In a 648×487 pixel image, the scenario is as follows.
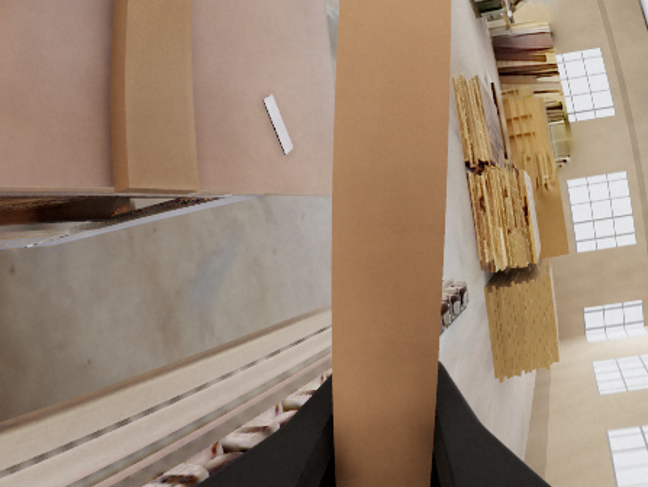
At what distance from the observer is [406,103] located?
0.070m

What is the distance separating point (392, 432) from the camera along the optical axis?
79mm

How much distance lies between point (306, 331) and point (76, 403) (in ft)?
0.587

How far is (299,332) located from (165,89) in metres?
0.218

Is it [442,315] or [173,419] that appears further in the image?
[442,315]

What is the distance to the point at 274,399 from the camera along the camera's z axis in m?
0.225

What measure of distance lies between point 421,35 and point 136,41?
12.91 inches

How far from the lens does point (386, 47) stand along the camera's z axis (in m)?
0.069

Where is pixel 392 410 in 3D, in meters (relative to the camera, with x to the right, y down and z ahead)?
(0.011, 0.029, 0.079)

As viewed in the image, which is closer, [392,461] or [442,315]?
[392,461]

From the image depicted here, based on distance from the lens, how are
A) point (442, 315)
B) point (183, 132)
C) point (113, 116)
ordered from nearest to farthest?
point (113, 116) → point (183, 132) → point (442, 315)

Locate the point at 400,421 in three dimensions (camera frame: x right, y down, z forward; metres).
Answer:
(0.013, 0.032, 0.079)

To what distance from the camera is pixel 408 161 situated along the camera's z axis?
71 millimetres

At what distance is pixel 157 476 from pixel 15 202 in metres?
0.620

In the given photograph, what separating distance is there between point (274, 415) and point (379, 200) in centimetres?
18.8

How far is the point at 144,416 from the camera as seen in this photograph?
0.635ft

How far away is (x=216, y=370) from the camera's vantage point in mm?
259

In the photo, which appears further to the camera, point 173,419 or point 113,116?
point 113,116

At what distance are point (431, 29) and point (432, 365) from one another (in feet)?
0.181

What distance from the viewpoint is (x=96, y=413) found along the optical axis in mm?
193

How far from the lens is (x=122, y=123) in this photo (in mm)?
317

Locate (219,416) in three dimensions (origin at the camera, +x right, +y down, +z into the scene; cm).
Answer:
(-4.8, 7.6, 19.7)

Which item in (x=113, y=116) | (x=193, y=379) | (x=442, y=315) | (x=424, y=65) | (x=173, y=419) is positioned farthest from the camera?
(x=442, y=315)
